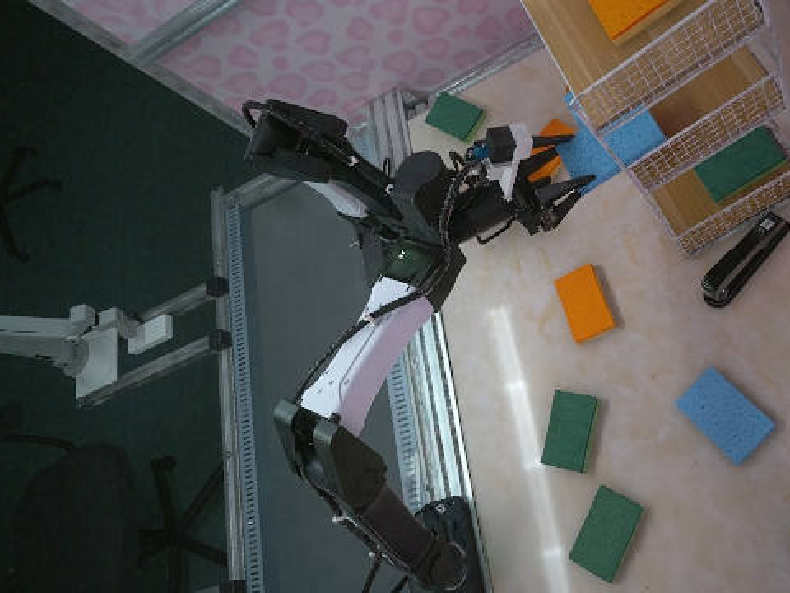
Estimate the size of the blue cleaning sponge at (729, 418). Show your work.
Actual span ≈ 11.9 cm
Edges: (693, 383), (758, 446)
Span in pixels = √((758 - 693)² + (446 - 383)²) = 91 px
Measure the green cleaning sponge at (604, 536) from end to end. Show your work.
Actual span ≈ 11.5 cm
Edges: (589, 571), (623, 495)
Span in pixels = √((623 - 589)² + (571 - 495)²) = 83 px
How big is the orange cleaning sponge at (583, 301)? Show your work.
Actual span ≈ 11.5 cm
Edges: (572, 271), (597, 337)
Span in pixels = √((597 - 572)² + (337 - 271)²) = 71 px
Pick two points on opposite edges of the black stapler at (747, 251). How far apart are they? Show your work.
Actual span ≈ 15.5 cm
Edges: (706, 302), (777, 216)
Span in pixels = √((777 - 706)² + (302 - 216)²) = 112 px
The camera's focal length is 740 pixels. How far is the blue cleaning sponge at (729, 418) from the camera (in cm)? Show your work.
Depth = focal length · actual span / span in pixels = 740 · 11.9 / 91 = 96.8 cm
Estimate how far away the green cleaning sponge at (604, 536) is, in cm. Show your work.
Depth = focal length · actual span / span in pixels = 740 · 11.5 / 83 = 102.5 cm
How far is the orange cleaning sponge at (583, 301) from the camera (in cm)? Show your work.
Depth = focal length · actual span / span in pixels = 740 · 11.5 / 71 = 119.9 cm
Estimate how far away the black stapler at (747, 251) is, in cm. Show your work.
Depth = focal length · actual span / span in pixels = 740 · 15.5 / 112 = 102.4 cm
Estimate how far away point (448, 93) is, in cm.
146.2
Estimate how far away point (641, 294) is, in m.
1.134
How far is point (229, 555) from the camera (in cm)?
138.4
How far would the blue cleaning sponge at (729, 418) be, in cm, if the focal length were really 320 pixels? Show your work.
Depth = focal length · actual span / span in pixels = 320 · 11.9 / 91 = 41.8 cm
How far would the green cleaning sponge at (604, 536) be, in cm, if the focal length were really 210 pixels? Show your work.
Depth = focal length · actual span / span in pixels = 210 · 11.5 / 83 = 29.1 cm
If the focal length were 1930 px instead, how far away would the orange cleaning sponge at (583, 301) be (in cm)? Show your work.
Depth = focal length · actual span / span in pixels = 1930 · 11.5 / 71 = 312.6 cm
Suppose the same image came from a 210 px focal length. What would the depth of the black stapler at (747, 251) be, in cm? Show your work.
Depth = focal length · actual span / span in pixels = 210 · 15.5 / 112 = 29.1 cm
